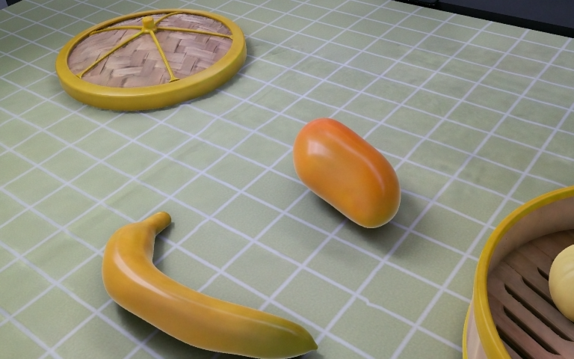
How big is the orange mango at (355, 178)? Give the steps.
Real span ~ 10.4 cm
Endpoints: (297, 134), (397, 210)
Span in the image = sqrt((397 - 297)**2 + (210 - 134)**2) = 126 px
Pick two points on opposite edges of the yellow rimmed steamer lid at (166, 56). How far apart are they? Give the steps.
Real span ~ 21.2 cm
Endpoints: (57, 75), (245, 43)
Span in the image = sqrt((245 - 57)**2 + (75 - 43)**2) = 191 px
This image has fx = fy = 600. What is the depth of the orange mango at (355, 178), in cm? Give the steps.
Distance = focal length * real span / span in the image = 600 * 10.4 / 126 = 49.5 cm
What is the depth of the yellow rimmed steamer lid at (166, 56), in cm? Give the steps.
Distance = focal length * real span / span in the image = 600 * 21.2 / 191 = 66.6 cm
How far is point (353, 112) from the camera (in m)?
0.605
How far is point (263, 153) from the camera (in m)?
0.561
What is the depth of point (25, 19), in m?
0.837
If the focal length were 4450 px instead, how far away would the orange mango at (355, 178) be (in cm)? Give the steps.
Distance = focal length * real span / span in the image = 4450 * 10.4 / 126 = 367.3 cm
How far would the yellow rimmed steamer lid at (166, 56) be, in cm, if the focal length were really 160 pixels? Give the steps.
Distance = focal length * real span / span in the image = 160 * 21.2 / 191 = 17.8 cm
